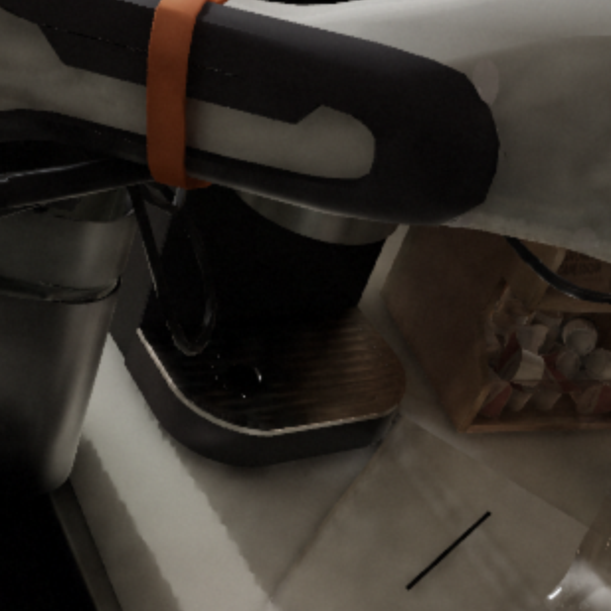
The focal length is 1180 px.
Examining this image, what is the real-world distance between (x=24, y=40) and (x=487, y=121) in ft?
0.516

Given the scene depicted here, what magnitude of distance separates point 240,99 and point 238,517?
0.472 m

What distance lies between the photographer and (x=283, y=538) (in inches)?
31.63

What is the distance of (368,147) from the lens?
0.379 metres

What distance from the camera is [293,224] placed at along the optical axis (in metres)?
0.722

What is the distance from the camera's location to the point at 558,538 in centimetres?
88.9

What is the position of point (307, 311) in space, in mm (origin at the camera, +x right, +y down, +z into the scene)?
(2, 5, 953)

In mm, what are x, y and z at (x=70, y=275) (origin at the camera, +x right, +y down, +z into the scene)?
(-129, -16, 653)

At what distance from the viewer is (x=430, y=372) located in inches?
39.15

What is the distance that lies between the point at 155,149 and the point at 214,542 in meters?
0.431

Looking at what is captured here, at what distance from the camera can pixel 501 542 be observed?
2.836 ft

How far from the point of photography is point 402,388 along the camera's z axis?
2.991ft

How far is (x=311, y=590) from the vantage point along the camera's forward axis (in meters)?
0.773

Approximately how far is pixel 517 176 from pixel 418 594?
1.573ft
